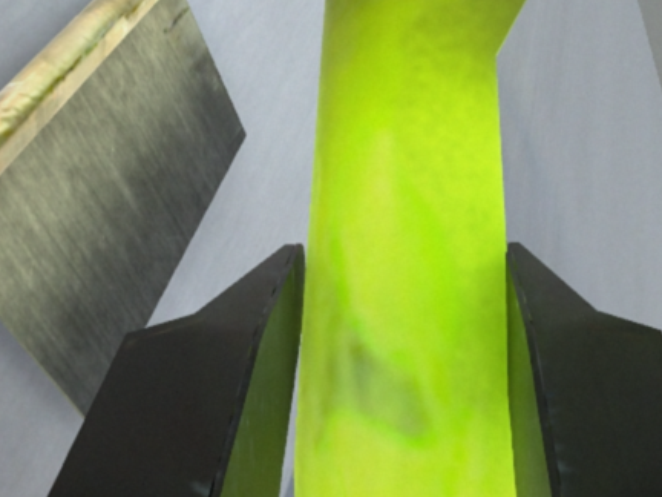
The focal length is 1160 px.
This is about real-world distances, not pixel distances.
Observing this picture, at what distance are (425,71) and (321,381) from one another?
35 millimetres

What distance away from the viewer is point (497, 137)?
12.8cm

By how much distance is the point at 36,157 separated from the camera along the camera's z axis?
38.2 cm

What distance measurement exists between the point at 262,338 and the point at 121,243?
320 mm

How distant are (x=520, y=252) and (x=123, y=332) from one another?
29.4cm

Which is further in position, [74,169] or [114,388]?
[74,169]

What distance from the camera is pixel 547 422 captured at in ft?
0.29

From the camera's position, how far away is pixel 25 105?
37.2cm

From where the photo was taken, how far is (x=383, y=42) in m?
0.13

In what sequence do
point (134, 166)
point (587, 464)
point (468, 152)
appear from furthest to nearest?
point (134, 166)
point (468, 152)
point (587, 464)

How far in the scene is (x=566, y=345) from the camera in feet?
0.32

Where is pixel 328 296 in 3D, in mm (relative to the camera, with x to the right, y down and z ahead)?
(0, 5, 126)

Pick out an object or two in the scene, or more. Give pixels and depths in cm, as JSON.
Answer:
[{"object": "wide scraper", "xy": [89, 121], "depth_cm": 41.3}]

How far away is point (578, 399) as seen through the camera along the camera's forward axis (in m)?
0.09

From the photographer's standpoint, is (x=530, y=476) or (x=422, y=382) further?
(x=422, y=382)

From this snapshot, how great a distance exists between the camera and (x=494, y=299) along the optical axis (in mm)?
123

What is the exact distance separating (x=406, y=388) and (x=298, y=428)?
0.051ft

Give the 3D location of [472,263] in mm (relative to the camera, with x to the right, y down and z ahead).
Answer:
(15, 2, 123)
